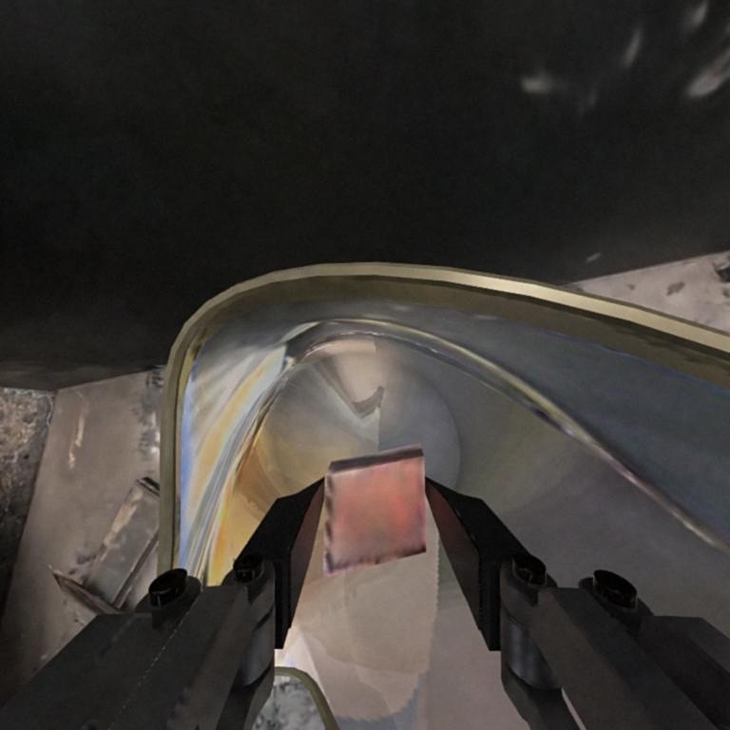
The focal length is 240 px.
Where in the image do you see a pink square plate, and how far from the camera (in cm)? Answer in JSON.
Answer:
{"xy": [393, 519], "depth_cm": 10.5}

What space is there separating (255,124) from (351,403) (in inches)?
6.40

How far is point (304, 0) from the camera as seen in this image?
6.6 cm

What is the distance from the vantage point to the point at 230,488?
0.135m

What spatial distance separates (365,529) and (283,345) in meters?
0.092

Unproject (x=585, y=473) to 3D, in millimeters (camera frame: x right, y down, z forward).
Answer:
(74, 37, 82)

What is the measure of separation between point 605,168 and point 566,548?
19.4 cm

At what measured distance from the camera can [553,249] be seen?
8.06 inches

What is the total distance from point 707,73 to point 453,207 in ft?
0.340

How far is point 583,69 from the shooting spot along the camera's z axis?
0.303 ft

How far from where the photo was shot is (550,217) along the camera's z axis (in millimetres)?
166

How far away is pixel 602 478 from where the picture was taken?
0.253ft

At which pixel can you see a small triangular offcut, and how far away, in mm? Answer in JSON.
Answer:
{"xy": [83, 606], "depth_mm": 219}

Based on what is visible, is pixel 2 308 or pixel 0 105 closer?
pixel 0 105

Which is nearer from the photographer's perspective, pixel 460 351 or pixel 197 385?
pixel 197 385

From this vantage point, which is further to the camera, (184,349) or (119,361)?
(119,361)

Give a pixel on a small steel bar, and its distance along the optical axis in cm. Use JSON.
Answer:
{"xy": [128, 545], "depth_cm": 23.8}

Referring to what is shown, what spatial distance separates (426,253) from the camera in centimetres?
17.7

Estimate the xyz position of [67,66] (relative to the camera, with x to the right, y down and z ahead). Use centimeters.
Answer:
(-8.4, -8.5, 6.9)

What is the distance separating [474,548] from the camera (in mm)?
60
